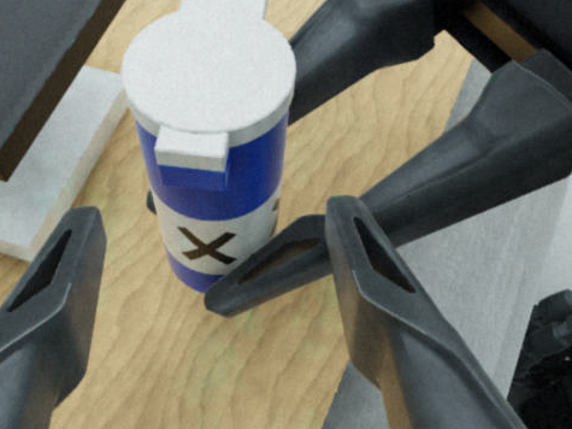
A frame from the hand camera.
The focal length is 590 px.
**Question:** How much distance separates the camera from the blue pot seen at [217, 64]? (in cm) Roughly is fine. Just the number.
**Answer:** 9

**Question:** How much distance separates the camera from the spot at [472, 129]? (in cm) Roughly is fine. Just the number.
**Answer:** 11

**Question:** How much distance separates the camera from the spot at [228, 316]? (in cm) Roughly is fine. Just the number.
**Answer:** 12

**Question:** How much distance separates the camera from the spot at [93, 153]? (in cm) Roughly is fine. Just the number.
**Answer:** 20

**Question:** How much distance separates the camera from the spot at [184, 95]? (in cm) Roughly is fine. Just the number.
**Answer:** 9

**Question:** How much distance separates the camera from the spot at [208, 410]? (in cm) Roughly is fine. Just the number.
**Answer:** 16

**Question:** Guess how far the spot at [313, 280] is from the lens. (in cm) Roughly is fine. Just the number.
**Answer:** 13

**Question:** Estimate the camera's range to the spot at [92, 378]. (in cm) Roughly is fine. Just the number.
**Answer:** 17

